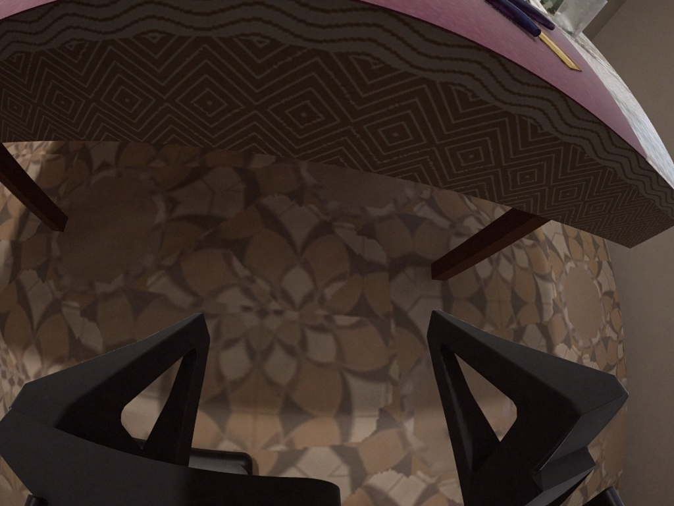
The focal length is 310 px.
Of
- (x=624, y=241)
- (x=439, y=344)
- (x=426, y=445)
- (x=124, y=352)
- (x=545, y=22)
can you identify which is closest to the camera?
(x=124, y=352)

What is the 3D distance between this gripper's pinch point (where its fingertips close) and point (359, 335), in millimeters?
791

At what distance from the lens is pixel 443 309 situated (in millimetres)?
973

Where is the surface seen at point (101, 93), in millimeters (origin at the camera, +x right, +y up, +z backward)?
(-205, 138, -186)

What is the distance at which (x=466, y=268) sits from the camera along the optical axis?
2.919 ft

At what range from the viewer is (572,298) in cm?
116.5

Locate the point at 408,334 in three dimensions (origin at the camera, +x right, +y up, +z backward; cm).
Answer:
(22.1, -25.2, -91.2)

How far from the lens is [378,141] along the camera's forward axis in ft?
0.850

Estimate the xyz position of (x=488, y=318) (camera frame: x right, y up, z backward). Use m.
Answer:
(0.548, -0.237, -1.004)

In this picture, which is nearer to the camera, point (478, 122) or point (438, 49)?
point (438, 49)

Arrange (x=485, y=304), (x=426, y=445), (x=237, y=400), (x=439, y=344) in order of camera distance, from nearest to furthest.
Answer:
(x=439, y=344)
(x=237, y=400)
(x=426, y=445)
(x=485, y=304)

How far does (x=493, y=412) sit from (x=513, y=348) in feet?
3.578

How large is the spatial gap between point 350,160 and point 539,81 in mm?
185

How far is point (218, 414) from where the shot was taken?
70.0cm

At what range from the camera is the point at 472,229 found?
113.1cm

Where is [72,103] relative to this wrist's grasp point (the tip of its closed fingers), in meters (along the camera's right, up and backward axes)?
(-0.240, 0.168, -0.072)

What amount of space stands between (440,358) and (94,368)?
0.358 ft

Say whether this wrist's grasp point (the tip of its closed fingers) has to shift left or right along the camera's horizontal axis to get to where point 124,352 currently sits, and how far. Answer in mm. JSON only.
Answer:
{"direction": "left", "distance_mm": 49}

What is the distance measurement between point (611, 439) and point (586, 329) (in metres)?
0.688

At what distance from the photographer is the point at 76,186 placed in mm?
801

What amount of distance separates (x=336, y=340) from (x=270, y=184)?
54.2cm

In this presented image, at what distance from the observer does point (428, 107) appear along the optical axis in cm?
21.6

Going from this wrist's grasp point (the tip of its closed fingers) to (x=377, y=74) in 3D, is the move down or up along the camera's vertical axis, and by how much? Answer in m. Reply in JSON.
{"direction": "up", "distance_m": 0.155}

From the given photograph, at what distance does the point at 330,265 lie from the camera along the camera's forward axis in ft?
3.061

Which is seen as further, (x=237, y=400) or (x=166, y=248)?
(x=166, y=248)

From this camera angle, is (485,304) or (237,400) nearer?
(237,400)

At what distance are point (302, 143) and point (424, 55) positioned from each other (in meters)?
0.135
